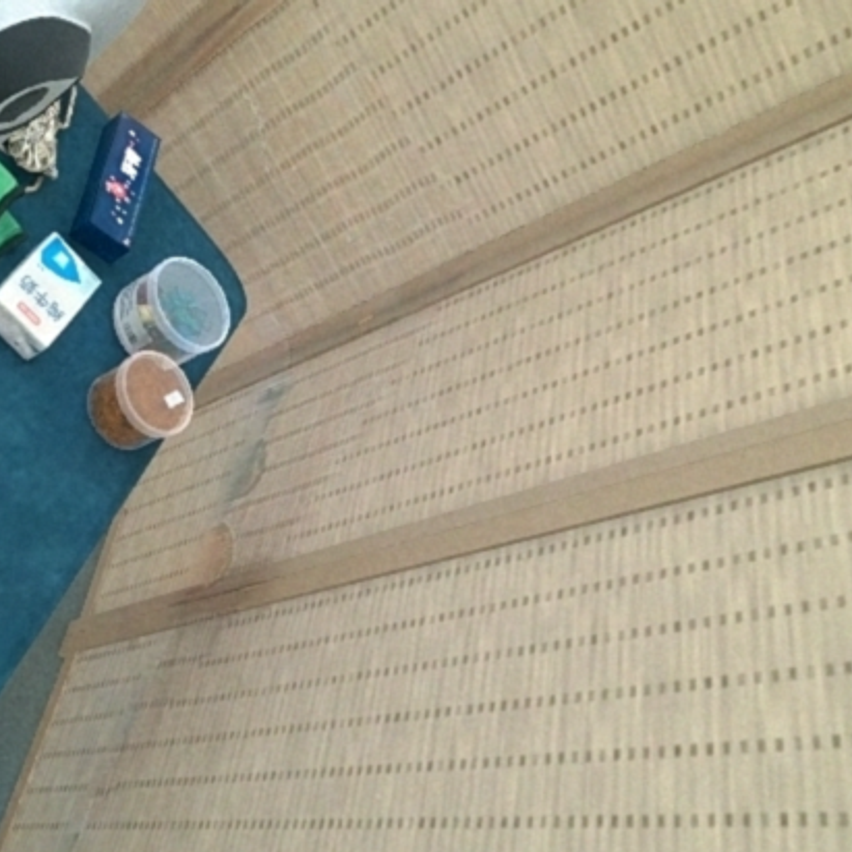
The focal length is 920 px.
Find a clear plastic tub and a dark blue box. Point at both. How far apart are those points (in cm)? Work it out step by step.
Clear plastic tub: at (131, 316), depth ~ 94.4 cm
Dark blue box: at (119, 204), depth ~ 95.9 cm
Difference across the image ~ 12.1 cm
Depth difference = 95.9 - 94.4 = 1.5 cm
Straight-line distance = sqrt(difference across the image**2 + depth difference**2) = sqrt(12.1**2 + 1.5**2) = 12.2 cm
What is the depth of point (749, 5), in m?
1.09
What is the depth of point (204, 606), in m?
1.46
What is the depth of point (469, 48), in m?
1.26
